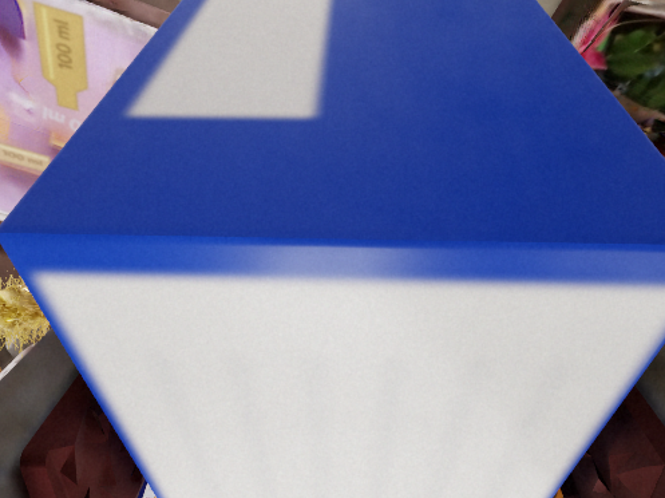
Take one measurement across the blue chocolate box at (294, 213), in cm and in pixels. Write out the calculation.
Actual size ≈ 5.1 cm
Endpoints: (121, 74), (587, 450)
Size in pixels = √((587 - 121)² + (450 - 74)²) = 599 px
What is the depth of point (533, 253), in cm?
2.9
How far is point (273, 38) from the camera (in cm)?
5.1
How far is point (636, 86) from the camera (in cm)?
84.7
